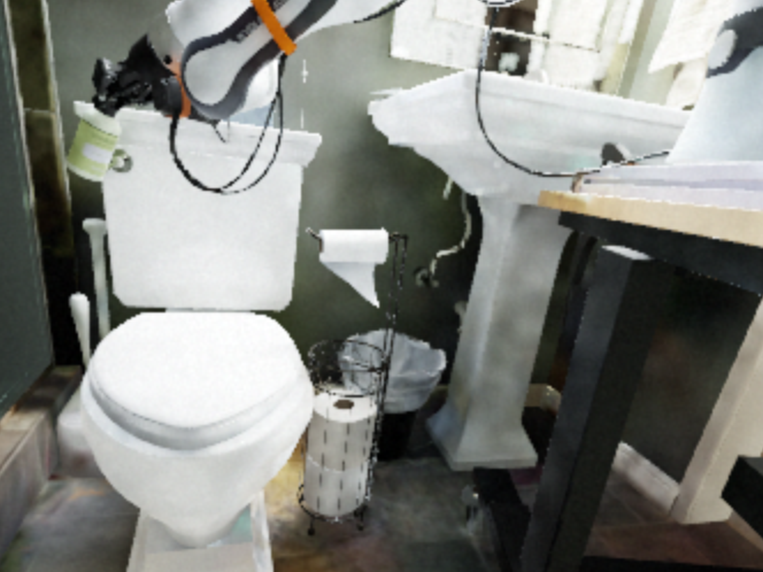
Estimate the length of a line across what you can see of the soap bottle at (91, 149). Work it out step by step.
Real span: about 13.6 cm
Opposite edges: (82, 176), (108, 103)
Apparent span = sqrt((108 - 82)^2 + (176 - 103)^2) = 77 px
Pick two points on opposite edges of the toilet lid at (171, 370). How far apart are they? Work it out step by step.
Real span: about 29.3 cm
Opposite edges: (92, 370), (294, 370)
Apparent span = 294 - 92 = 202 px
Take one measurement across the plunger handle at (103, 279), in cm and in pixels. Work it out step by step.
Real span: about 25.3 cm
Opposite edges: (94, 218), (110, 325)
Apparent span = sqrt((110 - 94)^2 + (325 - 218)^2) = 108 px
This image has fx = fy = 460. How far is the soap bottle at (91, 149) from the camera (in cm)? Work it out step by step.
Distance from the camera = focal length * real span / apparent span = 460 * 13.6 / 77 = 81.2 cm
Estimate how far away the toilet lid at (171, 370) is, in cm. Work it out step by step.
Distance from the camera = focal length * real span / apparent span = 460 * 29.3 / 202 = 66.7 cm
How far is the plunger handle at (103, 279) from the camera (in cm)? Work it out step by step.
Distance from the camera = focal length * real span / apparent span = 460 * 25.3 / 108 = 107.8 cm
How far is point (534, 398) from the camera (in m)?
1.639
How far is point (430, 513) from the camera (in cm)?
107.3
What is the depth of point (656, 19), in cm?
124.7
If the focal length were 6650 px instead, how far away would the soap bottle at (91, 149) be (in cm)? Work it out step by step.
Distance from the camera = focal length * real span / apparent span = 6650 * 13.6 / 77 = 1174.5 cm
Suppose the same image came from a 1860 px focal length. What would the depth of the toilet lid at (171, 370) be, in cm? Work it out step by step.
Distance from the camera = focal length * real span / apparent span = 1860 * 29.3 / 202 = 269.8 cm
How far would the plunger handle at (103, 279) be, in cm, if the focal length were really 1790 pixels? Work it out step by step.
Distance from the camera = focal length * real span / apparent span = 1790 * 25.3 / 108 = 419.3 cm
